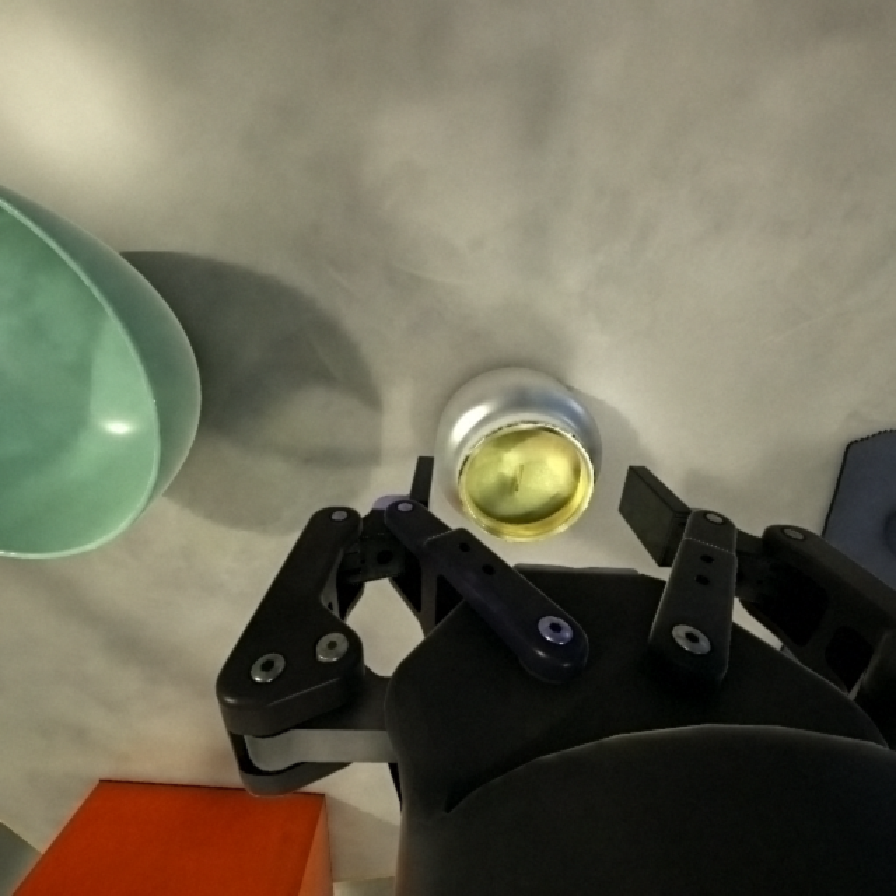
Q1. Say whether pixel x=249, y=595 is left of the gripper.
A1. Yep

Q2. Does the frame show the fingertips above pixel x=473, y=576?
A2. Yep

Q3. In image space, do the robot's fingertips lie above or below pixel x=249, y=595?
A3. Above

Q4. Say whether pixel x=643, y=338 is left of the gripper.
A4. Nope

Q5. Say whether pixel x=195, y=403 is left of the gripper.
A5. Yep

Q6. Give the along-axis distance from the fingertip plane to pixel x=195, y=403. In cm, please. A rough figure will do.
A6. 1cm

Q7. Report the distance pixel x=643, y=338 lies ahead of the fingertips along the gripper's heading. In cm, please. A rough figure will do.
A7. 6cm

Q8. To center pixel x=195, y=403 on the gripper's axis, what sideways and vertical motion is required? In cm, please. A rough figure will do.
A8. Left by 15cm; up by 3cm

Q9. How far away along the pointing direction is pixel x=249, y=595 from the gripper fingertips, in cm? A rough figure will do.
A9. 5cm

